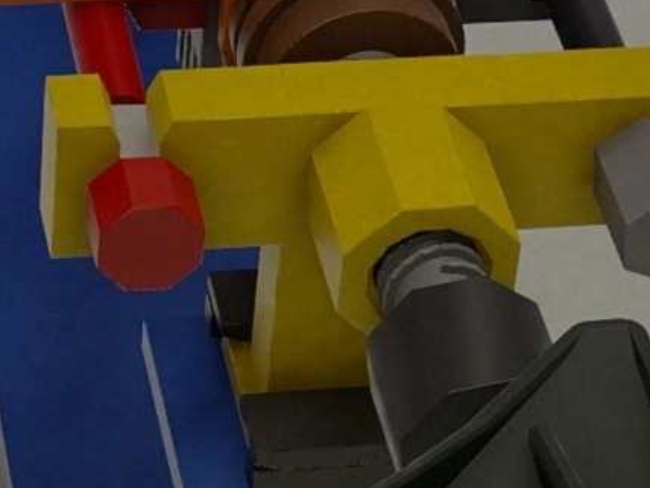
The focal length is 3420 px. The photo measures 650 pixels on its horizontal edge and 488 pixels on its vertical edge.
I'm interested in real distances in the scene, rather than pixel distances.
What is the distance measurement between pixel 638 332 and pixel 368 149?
3.91 inches

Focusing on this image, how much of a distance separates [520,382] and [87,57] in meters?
0.163

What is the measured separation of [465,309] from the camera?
60.7 centimetres

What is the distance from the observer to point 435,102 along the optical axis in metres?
0.652

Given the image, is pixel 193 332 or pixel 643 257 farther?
pixel 193 332

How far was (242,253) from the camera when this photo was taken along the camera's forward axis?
2.880 feet

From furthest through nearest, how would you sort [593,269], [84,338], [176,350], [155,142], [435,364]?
1. [593,269]
2. [84,338]
3. [176,350]
4. [155,142]
5. [435,364]

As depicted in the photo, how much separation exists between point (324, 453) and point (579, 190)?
72 mm

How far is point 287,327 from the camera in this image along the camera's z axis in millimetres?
680

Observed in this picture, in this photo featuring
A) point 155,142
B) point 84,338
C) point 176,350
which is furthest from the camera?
point 84,338

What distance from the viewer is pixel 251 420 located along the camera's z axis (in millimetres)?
680

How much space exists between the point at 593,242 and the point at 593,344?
0.357 m

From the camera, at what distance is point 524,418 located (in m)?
0.540

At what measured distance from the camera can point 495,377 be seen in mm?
593

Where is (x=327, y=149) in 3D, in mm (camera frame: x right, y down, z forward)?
(0, -18, 649)

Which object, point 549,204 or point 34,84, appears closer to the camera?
point 549,204

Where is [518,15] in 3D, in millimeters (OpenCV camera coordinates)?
(41, -48, 723)

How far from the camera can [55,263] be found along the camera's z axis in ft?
2.849

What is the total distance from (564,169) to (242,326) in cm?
7.9

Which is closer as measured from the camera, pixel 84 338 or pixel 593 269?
pixel 84 338

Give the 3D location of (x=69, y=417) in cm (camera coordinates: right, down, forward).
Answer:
(-6.2, 4.2, 82.4)

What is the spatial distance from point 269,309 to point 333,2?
62mm

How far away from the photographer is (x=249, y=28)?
2.233 ft
